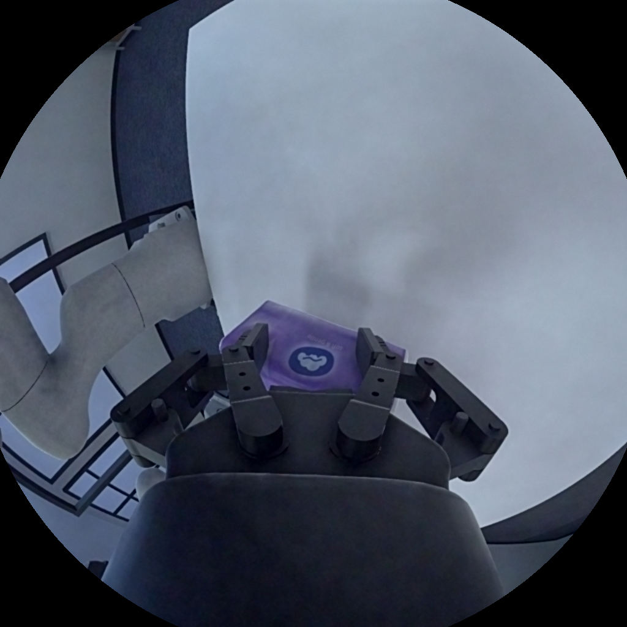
pixel (217,504) distance to camera (cm)	1.9
nearer item, pixel (56,261) vs pixel (178,259)	pixel (178,259)
excess range of pixel (224,377) relative to pixel (385,407) (cm)	3.8
pixel (167,366) distance to camera (cm)	8.6
camera depth of pixel (100,301) (cm)	18.8
estimated 3D distance, pixel (217,504) to pixel (100,301) (cm)	28.7
pixel (385,407) to pixel (224,377) straight line (cm)	7.5
